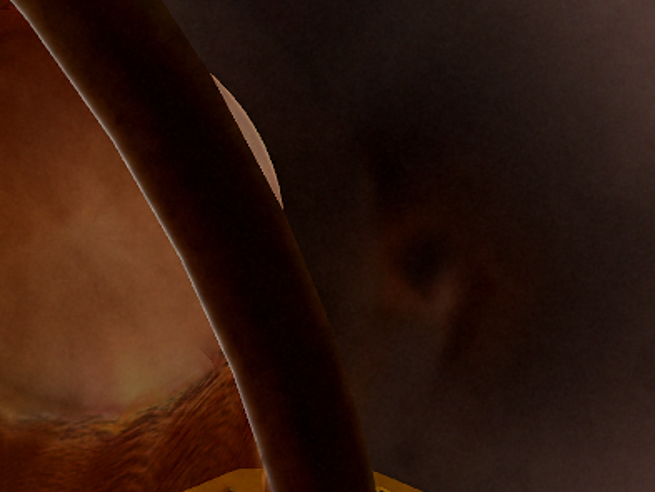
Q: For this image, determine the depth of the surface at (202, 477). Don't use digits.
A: Two hundred five millimetres
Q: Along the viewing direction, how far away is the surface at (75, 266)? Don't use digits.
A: Two hundred seventy-six millimetres
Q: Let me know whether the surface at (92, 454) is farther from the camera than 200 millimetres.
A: Yes
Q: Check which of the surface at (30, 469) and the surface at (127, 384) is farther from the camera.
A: The surface at (127, 384)
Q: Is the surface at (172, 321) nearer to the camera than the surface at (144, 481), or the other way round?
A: The surface at (144, 481)
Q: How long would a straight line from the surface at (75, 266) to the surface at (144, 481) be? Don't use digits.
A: One hundred thirteen millimetres
